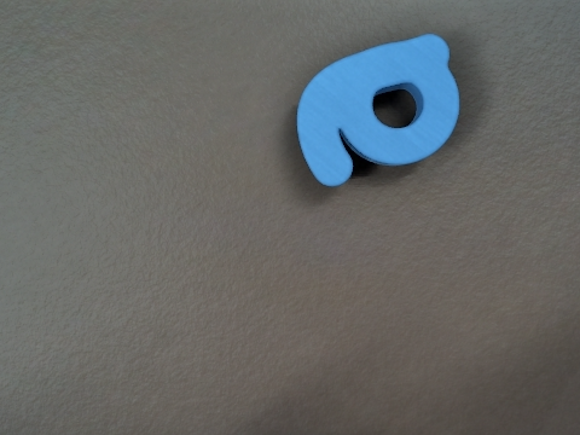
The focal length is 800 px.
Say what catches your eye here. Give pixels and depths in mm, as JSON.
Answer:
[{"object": "blue letter", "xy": [342, 103], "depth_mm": 149}]

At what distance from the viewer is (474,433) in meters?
0.162

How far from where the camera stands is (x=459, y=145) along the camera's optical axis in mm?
160

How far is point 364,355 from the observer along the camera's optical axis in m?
0.162

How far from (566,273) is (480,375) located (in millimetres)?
27

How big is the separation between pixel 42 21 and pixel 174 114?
1.28 inches

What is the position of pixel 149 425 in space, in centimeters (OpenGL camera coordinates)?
(-2.9, -4.3, -16.4)

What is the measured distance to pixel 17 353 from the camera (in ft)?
0.540

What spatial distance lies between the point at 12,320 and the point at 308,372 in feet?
0.203

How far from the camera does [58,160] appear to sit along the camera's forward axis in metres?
0.163

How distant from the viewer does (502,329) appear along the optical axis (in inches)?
6.34

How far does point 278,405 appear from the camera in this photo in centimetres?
16.3

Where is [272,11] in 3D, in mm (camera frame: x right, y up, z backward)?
(-3, 41, -160)

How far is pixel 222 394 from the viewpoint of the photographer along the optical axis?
164 mm

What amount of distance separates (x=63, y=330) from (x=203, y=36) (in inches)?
2.61
